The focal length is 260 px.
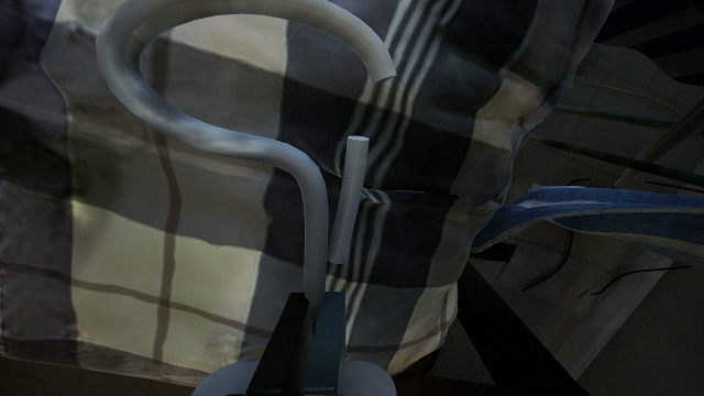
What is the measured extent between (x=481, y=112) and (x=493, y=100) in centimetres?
2.1

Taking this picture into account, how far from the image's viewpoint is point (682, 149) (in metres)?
0.957

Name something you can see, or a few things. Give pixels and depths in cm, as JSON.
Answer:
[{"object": "hanger", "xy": [123, 81], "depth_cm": 4.8}]

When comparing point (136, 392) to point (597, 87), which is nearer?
point (597, 87)

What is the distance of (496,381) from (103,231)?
0.527 m

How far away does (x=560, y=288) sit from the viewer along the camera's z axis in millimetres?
1127

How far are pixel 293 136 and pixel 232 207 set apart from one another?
7.9 centimetres

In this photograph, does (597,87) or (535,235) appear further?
(535,235)

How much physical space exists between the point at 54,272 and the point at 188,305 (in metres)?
0.120

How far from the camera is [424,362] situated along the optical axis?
16.31 inches

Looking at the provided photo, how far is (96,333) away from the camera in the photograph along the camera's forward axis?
0.256 metres

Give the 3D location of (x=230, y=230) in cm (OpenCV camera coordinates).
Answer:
(-10.4, 2.8, 21.8)

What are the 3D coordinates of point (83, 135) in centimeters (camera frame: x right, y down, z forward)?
(-20.4, -4.7, 19.4)

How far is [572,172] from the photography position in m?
0.975

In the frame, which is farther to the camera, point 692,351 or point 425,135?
point 692,351

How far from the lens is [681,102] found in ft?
2.982

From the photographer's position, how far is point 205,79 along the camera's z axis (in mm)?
169

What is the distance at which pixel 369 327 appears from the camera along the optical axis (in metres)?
0.253
